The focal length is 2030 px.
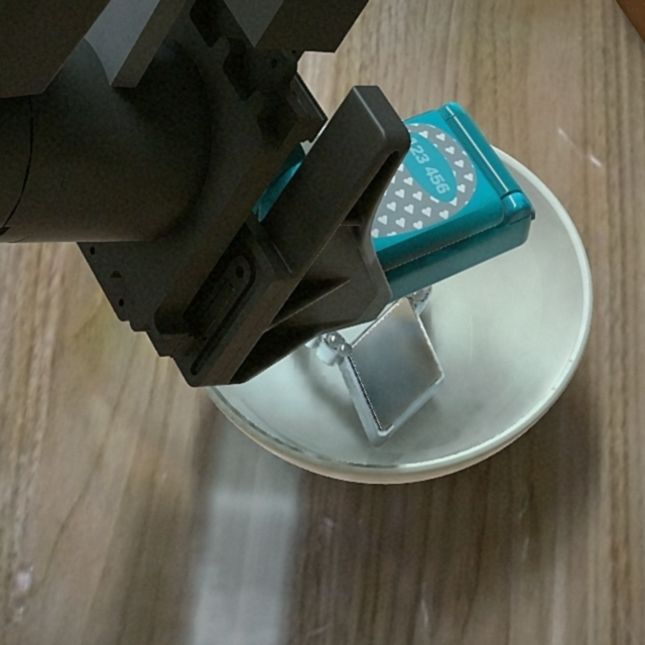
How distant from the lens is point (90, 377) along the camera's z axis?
29.04 inches

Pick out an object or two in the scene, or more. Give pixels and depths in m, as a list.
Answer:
- silver block [402,362]: 0.701 m

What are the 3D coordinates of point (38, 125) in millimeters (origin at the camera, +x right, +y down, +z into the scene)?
(-69, -48, 495)

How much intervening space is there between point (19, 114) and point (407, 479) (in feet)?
0.703

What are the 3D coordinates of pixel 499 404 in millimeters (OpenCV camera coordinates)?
(61, 28, 701)

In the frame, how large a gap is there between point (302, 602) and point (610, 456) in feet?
0.400

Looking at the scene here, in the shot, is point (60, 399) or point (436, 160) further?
point (60, 399)

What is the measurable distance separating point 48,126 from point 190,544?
24.1cm

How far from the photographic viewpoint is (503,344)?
0.718m

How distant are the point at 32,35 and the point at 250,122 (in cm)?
8.8

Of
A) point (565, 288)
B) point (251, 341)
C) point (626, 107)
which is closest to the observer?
point (251, 341)

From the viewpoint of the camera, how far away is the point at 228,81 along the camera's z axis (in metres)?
0.525

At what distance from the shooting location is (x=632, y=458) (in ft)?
2.354

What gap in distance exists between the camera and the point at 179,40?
0.540 metres

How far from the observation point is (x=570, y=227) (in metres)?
0.691

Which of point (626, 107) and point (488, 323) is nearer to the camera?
point (488, 323)

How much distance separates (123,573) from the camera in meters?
0.697

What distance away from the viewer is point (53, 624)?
688 mm
